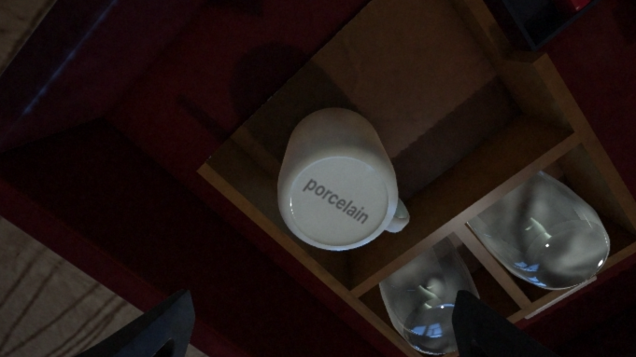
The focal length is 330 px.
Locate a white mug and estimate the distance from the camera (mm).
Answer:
(346,178), 188 mm

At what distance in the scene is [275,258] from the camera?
0.324 meters

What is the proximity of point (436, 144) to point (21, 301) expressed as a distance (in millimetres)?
1567

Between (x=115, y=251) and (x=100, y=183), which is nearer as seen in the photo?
(x=115, y=251)

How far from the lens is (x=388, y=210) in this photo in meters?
0.193

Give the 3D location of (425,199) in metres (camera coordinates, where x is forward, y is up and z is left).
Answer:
(0.271, -0.017, -0.089)

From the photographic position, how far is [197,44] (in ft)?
0.820

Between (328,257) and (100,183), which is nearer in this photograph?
(100,183)

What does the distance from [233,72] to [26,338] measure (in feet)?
5.302

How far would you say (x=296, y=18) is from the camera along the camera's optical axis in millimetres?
241

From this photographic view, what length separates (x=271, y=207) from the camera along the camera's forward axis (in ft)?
0.808

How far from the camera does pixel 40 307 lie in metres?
1.245

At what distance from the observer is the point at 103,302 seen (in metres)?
1.232

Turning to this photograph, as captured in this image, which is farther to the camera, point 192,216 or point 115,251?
point 192,216

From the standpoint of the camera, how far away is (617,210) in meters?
0.233

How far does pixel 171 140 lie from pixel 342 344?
0.801 ft

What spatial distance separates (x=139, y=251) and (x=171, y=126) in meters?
0.106

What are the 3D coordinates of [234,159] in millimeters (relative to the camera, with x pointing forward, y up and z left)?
(251, 14, 61)
